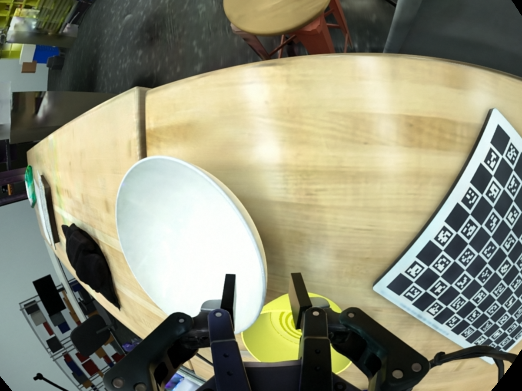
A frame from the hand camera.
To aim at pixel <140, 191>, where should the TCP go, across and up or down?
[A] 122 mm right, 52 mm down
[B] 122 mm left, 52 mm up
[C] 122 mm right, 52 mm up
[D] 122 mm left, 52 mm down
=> B
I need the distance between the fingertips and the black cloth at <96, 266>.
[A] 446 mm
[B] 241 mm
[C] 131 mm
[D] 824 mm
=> A
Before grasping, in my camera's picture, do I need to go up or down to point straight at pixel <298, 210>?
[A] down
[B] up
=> B
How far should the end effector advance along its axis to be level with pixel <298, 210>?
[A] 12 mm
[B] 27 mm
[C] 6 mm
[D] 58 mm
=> D
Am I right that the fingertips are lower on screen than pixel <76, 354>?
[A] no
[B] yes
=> A
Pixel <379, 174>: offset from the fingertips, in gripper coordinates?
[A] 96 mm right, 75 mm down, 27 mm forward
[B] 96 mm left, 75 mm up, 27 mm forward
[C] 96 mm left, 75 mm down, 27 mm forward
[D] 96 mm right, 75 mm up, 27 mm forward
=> D
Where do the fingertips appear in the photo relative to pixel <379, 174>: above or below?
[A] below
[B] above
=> A
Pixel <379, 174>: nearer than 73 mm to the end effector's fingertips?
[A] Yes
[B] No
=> B
